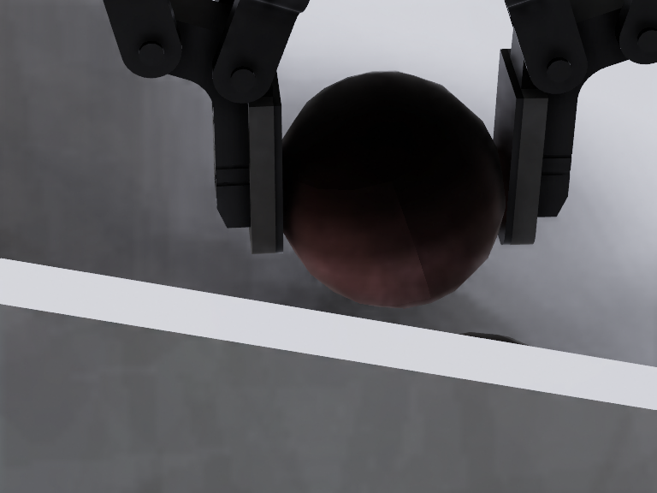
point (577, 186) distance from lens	57.2 cm
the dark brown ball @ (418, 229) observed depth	44.1 cm
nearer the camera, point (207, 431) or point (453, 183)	point (207, 431)
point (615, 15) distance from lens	44.5 cm
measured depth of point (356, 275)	44.9 cm
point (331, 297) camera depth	50.0 cm
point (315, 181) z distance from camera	45.2 cm
